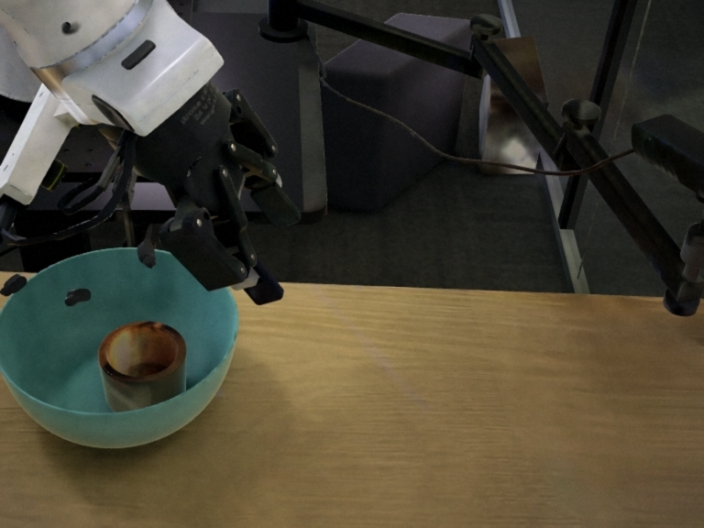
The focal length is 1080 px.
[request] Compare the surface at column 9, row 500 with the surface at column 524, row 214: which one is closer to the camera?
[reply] The surface at column 9, row 500, by the look of it.
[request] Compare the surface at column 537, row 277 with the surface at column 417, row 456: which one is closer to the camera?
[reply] The surface at column 417, row 456, by the look of it.
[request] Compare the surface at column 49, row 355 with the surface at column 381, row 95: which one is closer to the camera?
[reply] The surface at column 49, row 355, by the look of it.
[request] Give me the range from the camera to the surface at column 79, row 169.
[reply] It's roughly 1074 millimeters from the lens.
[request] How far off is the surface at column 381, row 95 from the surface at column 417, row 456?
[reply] About 1344 millimeters, straight-line.
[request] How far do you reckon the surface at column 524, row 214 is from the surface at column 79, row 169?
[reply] Somewhere around 1334 millimeters.
